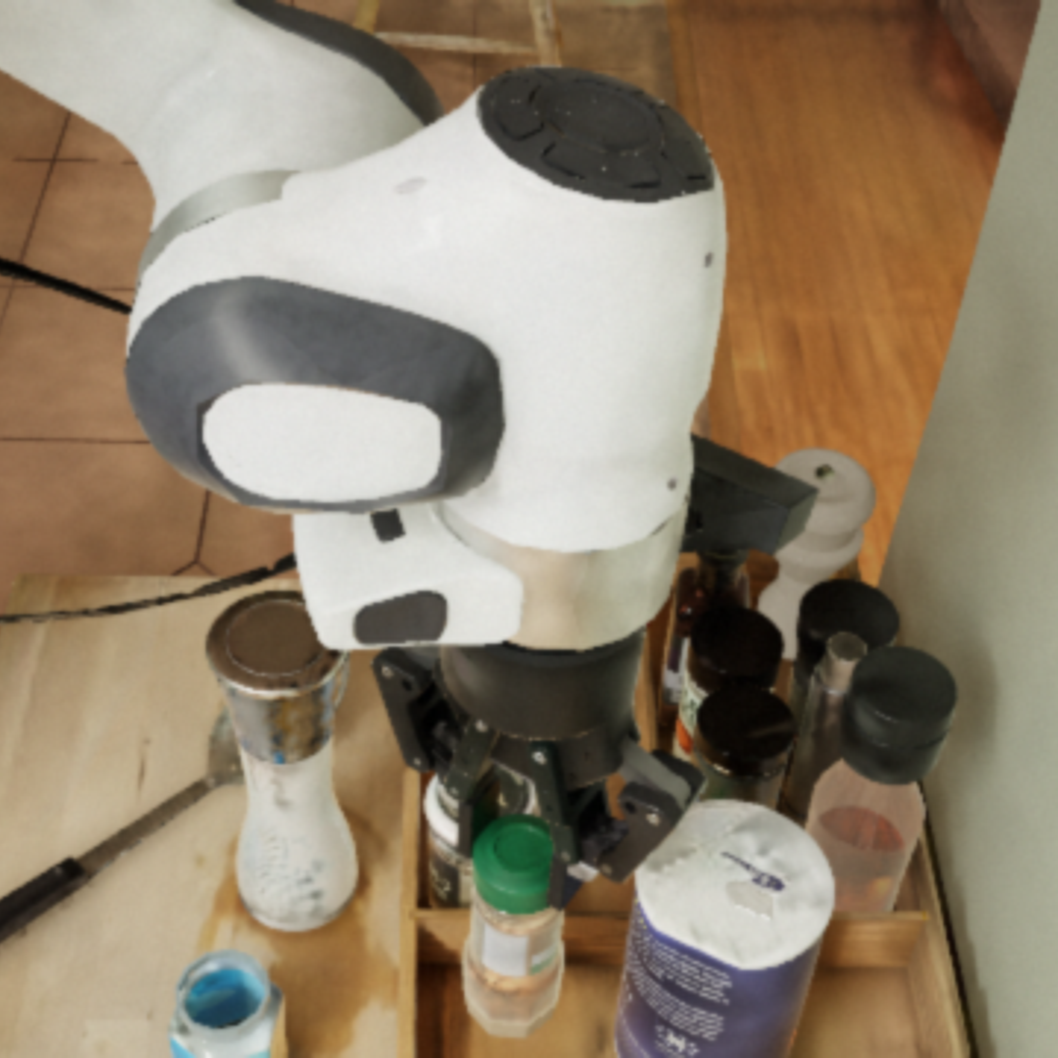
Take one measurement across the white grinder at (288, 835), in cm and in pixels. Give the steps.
Real size ~ 5.6 cm
Edge pixels: (238, 839), (349, 832)
Size in the image = sqrt((349 - 238)**2 + (839 - 832)**2) = 111 px
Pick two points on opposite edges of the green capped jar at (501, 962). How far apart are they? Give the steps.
Real size ~ 4.4 cm
Edge pixels: (464, 958), (564, 970)
Size in the image = sqrt((564 - 464)**2 + (970 - 958)**2) = 101 px
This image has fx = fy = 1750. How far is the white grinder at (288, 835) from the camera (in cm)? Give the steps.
Distance = focal length * real size / size in the image = 1750 * 5.6 / 111 = 88.3 cm
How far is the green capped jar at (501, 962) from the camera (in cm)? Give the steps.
Distance = focal length * real size / size in the image = 1750 * 4.4 / 101 = 76.2 cm
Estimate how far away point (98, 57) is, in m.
0.55
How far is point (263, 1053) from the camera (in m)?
0.80
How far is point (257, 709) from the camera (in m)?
0.78
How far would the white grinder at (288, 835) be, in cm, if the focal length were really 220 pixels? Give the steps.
Distance = focal length * real size / size in the image = 220 * 5.6 / 111 = 11.1 cm
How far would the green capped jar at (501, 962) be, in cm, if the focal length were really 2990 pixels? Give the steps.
Distance = focal length * real size / size in the image = 2990 * 4.4 / 101 = 130.3 cm
